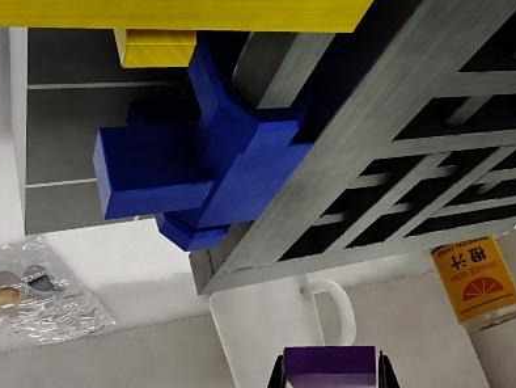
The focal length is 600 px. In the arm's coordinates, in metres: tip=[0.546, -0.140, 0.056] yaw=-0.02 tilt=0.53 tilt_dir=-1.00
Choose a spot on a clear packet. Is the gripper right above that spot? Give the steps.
Clear packet: pixel (12, 279)
Spot straight below the gripper: (278, 190)
Offset right in the image ≈ -0.134 m
Offset up in the image ≈ -0.187 m
Image right, in the arm's axes = (cos(yaw), sin(yaw)) = (cos(-0.02), sin(-0.02)) = (1.000, -0.020)
Image up, in the arm's axes = (-sin(yaw), cos(yaw)) = (0.020, 1.000)
Move = offset right × image right + offset up × image up = -0.134 × (1.000, -0.020) + (-0.187) × (0.020, 1.000) = (-0.138, -0.184) m
Goal = tip + move = (0.546, -0.140) + (-0.138, -0.184) = (0.408, -0.324) m
Length of the move = √((-0.138)² + (-0.184)²) = 0.230 m
Lined up (within 0.02 m)? 0.230 ≥ 0.02, so no
